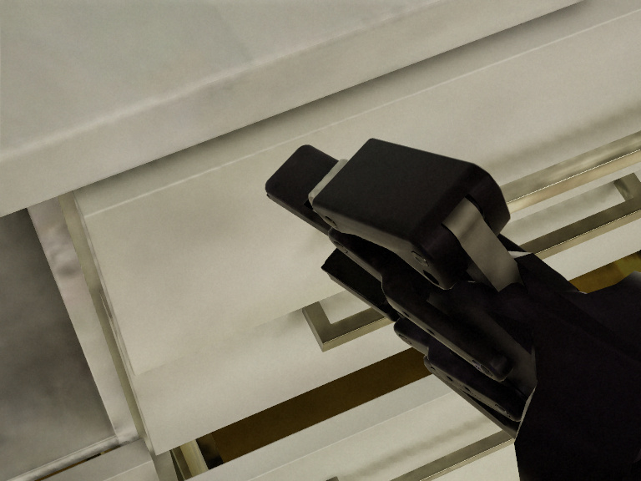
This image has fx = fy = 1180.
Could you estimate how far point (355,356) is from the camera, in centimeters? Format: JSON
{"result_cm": 82}
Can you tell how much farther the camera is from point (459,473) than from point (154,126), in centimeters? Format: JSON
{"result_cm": 57}
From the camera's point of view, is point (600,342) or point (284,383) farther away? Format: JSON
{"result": "point (284,383)"}
